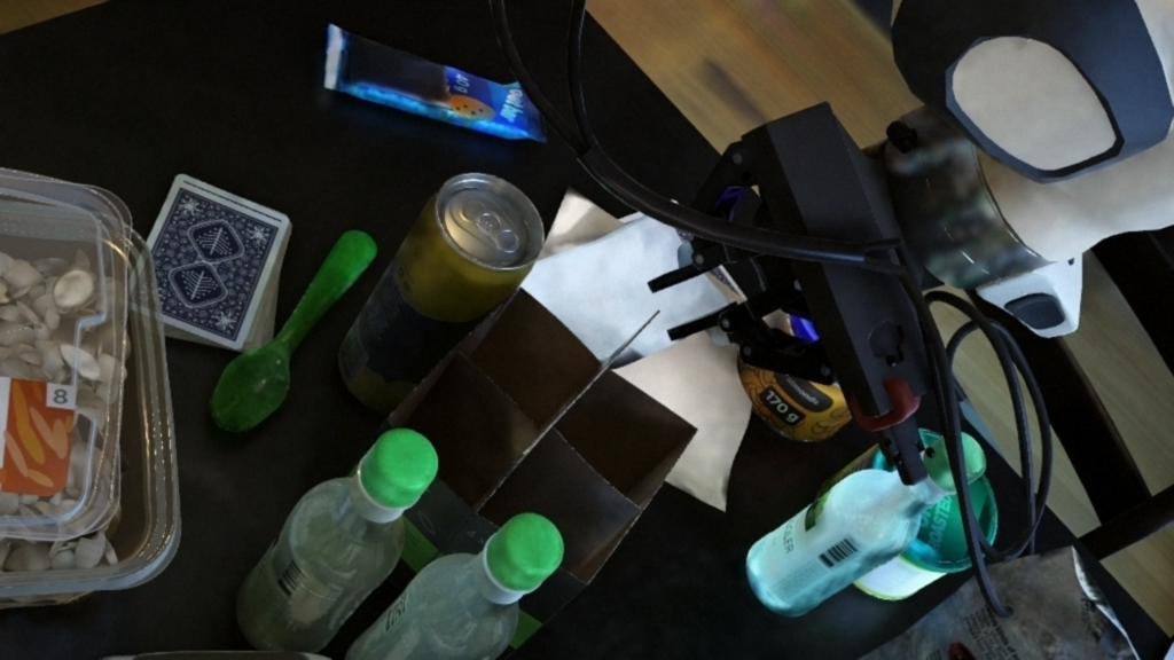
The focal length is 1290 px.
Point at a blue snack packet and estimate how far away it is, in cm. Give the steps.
Position in the image: (435, 86)
Endpoints: (325, 55), (544, 122)
Size in the image = sqrt((544 - 325)**2 + (122 - 55)**2) = 229 px
True size ~ 14.4 cm
Depth = focal length * true size / size in the image = 1290 * 14.4 / 229 = 81.1 cm
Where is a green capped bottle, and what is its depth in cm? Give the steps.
Position in the image: (835, 539)
Endpoints: (822, 496), (874, 569)
Size in the image = sqrt((874 - 822)**2 + (569 - 496)**2) = 90 px
True size ~ 4.6 cm
Depth = focal length * true size / size in the image = 1290 * 4.6 / 90 = 65.9 cm
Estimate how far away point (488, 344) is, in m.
0.660
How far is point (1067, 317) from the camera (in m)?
0.607
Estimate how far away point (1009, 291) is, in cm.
59.0
